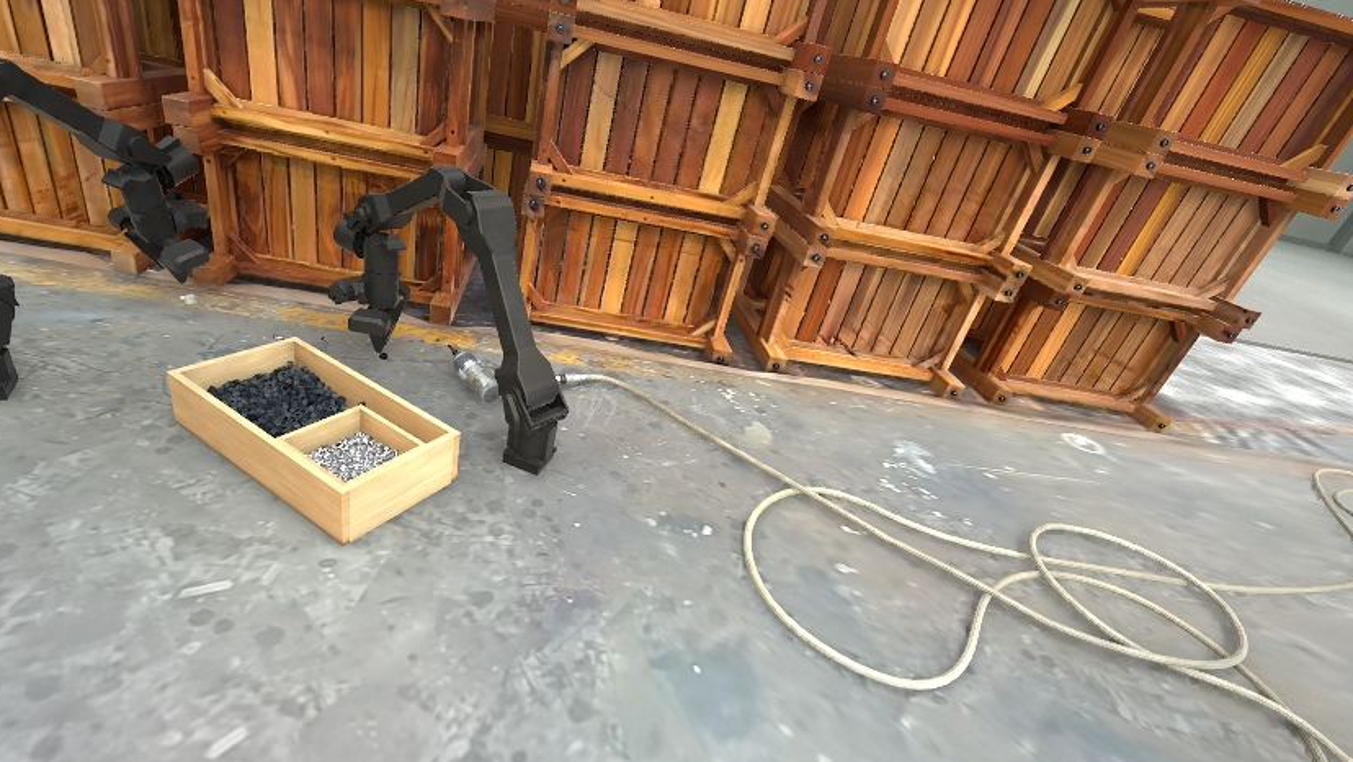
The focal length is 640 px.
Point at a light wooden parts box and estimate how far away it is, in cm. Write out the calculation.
Location: (234, 443)
Edge pixels: (189, 365), (420, 500)
Size in the image = √((420 - 189)² + (500 - 365)²) = 268 px
Real size ≈ 38.7 cm
Depth = focal length × real size / size in the image = 640 × 38.7 / 268 = 92.4 cm
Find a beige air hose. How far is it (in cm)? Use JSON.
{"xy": [1129, 646], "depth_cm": 90.4}
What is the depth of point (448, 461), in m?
0.898
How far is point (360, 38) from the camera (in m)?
1.174
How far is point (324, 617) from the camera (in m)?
0.696
